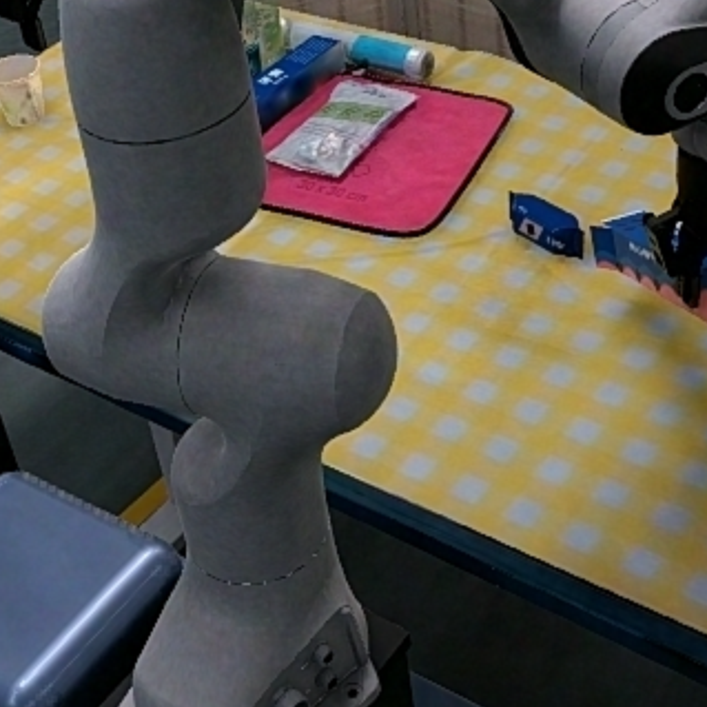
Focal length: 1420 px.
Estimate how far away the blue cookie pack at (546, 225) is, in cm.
161.3
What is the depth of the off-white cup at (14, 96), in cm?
198.8
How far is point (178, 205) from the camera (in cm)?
84.9
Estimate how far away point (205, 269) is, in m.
0.95
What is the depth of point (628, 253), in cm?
137.6
